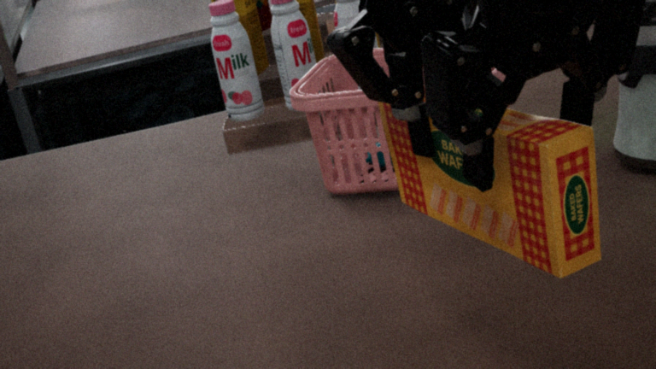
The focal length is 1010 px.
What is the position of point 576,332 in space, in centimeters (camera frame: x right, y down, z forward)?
(23.3, 13.9, 94.8)

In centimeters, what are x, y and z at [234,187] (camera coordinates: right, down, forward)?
(-13.7, 0.4, 148.2)

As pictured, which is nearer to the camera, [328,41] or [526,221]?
[526,221]

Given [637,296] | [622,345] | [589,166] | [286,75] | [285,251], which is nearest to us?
[589,166]

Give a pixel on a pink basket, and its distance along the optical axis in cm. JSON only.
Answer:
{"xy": [306, 90], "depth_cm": 135.4}

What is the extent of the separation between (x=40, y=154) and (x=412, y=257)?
3.034ft

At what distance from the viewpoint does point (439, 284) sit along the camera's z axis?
1087 millimetres

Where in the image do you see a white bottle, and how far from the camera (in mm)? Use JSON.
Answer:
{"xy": [232, 48], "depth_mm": 1575}

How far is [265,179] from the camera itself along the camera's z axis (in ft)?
4.877

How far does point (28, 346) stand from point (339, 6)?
0.716m

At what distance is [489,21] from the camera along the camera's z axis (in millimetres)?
552

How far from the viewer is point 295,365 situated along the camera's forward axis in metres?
0.993

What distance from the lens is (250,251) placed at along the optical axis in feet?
4.140

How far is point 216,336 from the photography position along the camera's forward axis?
1078 millimetres

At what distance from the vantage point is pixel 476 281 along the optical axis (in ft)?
3.536

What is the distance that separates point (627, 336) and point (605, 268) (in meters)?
0.135

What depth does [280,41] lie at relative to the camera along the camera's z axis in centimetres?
157.2

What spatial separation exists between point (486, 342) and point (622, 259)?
0.199 meters

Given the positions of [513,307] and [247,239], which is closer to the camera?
[513,307]
